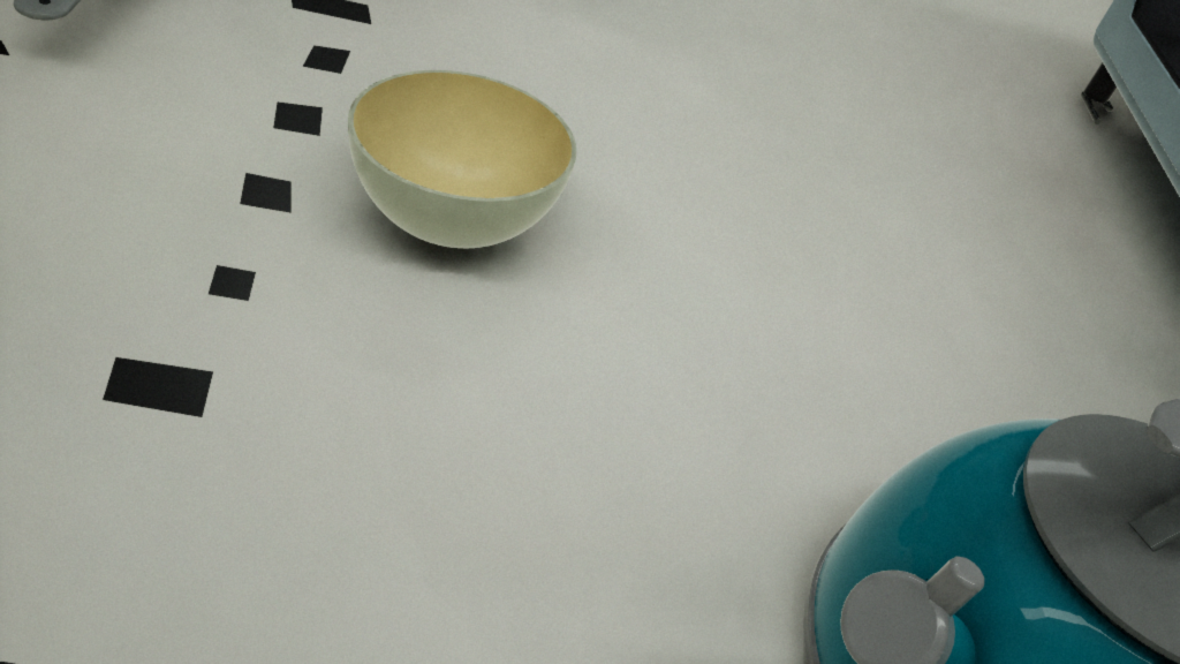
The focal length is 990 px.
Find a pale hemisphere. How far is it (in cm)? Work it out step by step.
Location: (494, 186)
Edge pixels: (352, 159), (575, 159)
Span in the image = 575 - 352 = 223 px
Physical span ~ 7.9 cm
Depth = focal length * physical span / span in the image = 990 * 7.9 / 223 = 35.1 cm
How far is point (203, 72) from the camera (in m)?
0.408
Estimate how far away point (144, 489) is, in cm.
26.4
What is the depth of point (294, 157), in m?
0.381
